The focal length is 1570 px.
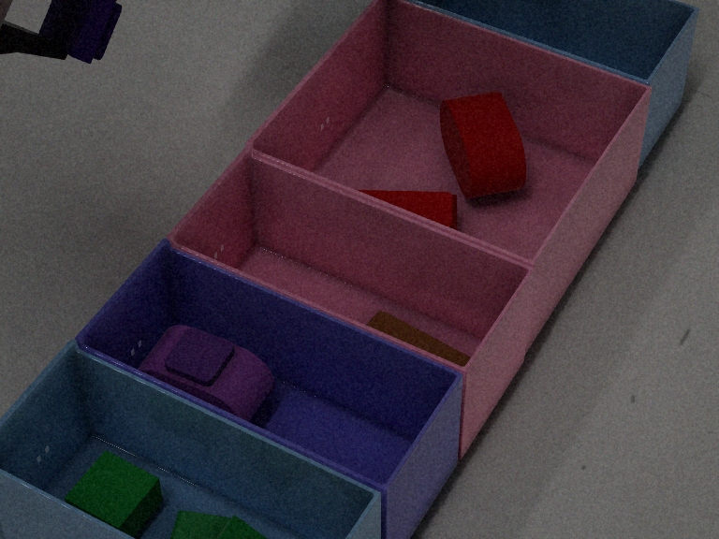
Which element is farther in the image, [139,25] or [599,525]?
[139,25]

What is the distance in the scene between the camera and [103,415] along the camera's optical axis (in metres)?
0.76

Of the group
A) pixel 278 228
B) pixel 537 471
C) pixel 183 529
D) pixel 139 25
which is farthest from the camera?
pixel 139 25

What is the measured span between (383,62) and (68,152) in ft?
0.64

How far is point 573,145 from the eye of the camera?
2.983ft

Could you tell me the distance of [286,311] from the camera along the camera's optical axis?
760 mm

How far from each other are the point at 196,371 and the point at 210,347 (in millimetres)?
16

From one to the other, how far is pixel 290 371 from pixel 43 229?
7.26 inches

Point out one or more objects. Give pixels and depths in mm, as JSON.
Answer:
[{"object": "red toy brick", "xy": [487, 163], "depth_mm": 860}, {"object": "small pink container", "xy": [480, 310], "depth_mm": 806}]

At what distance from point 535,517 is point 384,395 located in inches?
3.67

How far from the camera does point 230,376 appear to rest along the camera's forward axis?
759 mm

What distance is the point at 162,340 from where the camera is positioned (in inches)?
30.68

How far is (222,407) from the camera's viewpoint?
0.76 metres

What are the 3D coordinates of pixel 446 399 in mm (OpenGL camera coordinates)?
(39, -59, -713)

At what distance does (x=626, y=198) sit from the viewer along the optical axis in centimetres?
89.7

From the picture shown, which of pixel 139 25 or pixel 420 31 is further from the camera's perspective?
pixel 139 25

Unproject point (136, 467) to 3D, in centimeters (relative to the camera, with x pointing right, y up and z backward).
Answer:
(-10.5, -9.3, -74.1)

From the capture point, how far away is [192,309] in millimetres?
803
